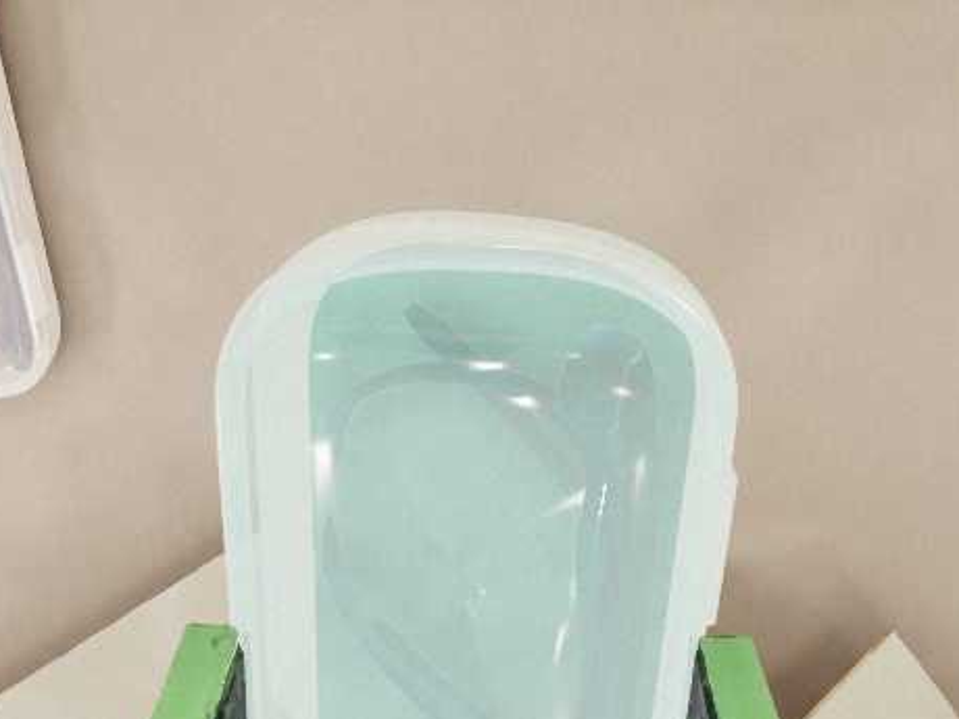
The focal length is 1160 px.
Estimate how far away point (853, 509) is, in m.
0.344
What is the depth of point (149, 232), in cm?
33.6
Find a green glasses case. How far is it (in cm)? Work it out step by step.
Position in the image: (507, 665)
Opposite edges: (223, 522), (731, 522)
Span in pixels = 731 − 223 = 508 px
Actual span ≈ 6.0 cm
Distance from the camera = focal length × actual span / span in pixels = 1160 × 6.0 / 508 = 13.7 cm
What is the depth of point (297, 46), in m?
0.304
